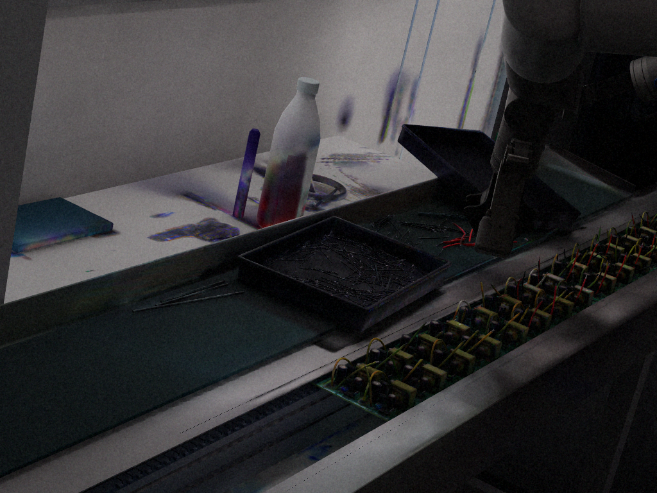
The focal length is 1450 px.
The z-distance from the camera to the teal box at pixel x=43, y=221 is 1.85m.
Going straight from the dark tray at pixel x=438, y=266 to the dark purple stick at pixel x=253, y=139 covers 0.40m.
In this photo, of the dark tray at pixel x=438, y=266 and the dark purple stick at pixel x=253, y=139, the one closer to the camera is the dark tray.
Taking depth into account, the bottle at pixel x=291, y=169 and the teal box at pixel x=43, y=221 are 0.35m apart.
